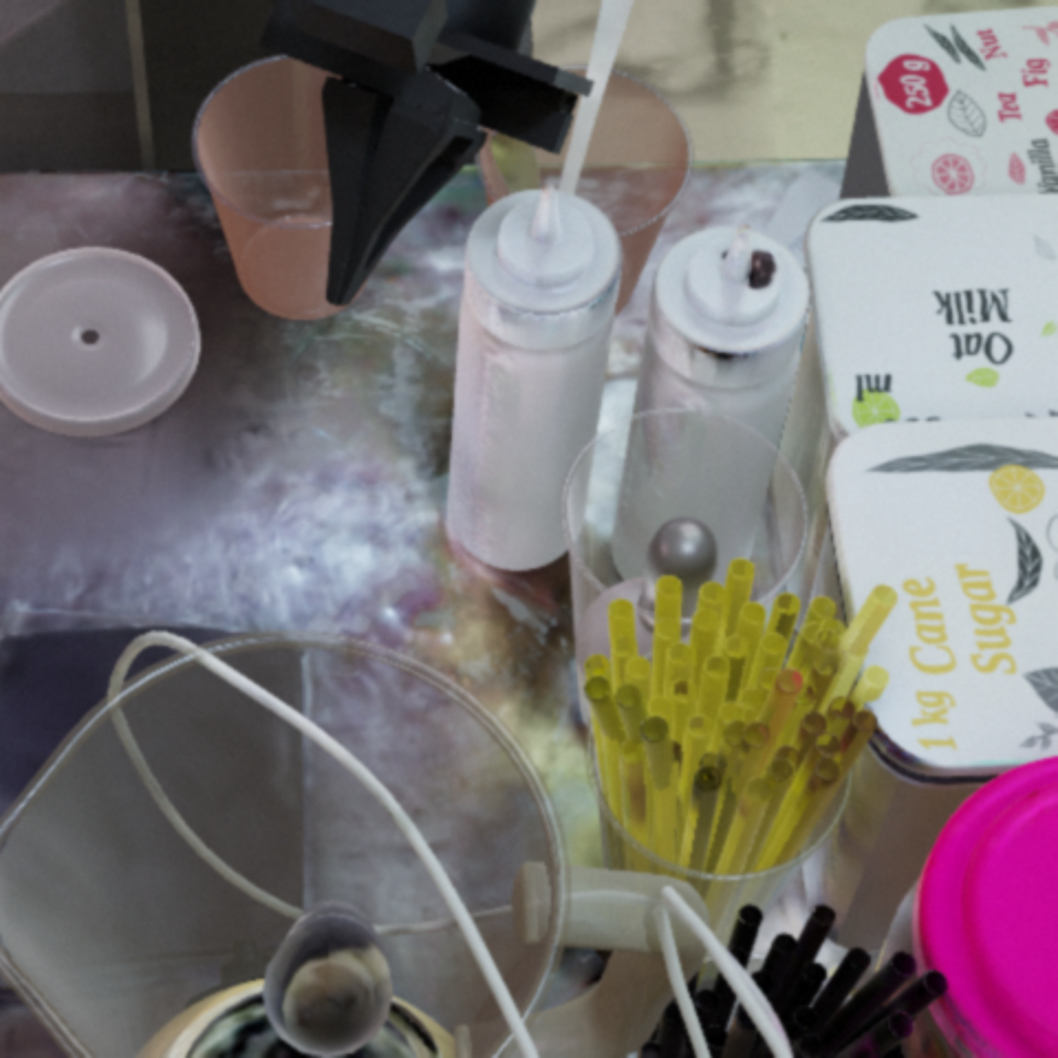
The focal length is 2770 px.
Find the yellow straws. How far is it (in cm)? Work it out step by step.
Pixel: (746, 776)
Opposite edges: (584, 689), (868, 742)
Apparent size = √((868 - 584)² + (742 - 689)²) = 289 px
True size ≈ 10.3 cm
Distance from the camera = focal length × true size / apparent size = 2770 × 10.3 / 289 = 98.7 cm
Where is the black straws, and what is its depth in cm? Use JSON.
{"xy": [783, 970], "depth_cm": 93.1}
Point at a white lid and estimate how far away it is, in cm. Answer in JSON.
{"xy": [47, 294], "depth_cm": 126.9}
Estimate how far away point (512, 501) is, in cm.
115.1
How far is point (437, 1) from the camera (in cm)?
84.8
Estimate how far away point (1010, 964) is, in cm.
88.0
